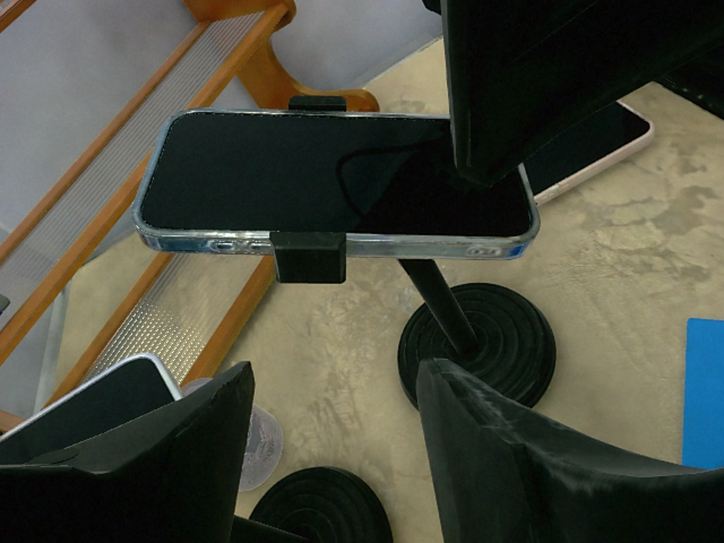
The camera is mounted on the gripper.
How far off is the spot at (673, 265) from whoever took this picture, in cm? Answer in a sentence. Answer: The spot at (673, 265) is at a depth of 34 centimeters.
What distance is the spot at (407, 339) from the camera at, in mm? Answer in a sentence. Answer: Measured from the camera, the spot at (407, 339) is 373 millimeters away.
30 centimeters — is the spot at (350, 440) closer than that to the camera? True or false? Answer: False
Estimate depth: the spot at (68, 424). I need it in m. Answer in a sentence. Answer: The depth of the spot at (68, 424) is 0.18 meters.
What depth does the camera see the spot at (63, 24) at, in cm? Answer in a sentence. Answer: The spot at (63, 24) lies at roughly 55 centimeters from the camera.
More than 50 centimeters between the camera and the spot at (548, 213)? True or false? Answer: False
